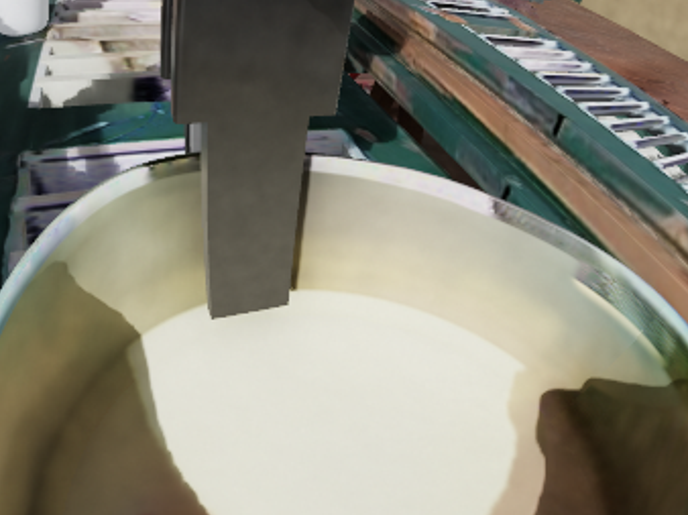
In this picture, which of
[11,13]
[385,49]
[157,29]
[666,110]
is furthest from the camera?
[385,49]

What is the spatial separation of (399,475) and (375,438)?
1.1 centimetres

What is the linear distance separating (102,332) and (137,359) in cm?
1.1

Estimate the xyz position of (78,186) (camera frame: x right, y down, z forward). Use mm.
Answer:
(-153, -35, 249)

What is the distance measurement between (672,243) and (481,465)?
411 millimetres

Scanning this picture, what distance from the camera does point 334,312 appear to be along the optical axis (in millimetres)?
132

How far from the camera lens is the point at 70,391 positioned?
0.318 feet

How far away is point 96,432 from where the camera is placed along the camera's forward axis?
0.10 metres

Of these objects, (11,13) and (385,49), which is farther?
(385,49)

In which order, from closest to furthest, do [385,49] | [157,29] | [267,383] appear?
[267,383]
[157,29]
[385,49]

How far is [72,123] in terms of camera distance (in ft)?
0.90

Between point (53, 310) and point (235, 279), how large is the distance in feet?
0.13

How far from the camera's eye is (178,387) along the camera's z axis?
0.11 m

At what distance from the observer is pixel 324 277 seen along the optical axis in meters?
0.13

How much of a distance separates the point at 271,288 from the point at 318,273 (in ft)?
0.08

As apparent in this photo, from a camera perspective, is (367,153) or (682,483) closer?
(682,483)

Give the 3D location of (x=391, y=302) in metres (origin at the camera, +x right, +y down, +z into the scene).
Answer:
(0.013, 0.013, 0.136)

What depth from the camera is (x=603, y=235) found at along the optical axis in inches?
17.80

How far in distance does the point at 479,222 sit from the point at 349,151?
0.723 ft

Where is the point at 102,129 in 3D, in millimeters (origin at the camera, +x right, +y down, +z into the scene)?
(-156, -75, 277)

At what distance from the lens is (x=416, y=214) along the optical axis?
4.63 inches

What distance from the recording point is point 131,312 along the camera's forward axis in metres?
0.11

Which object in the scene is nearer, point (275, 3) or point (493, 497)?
point (275, 3)
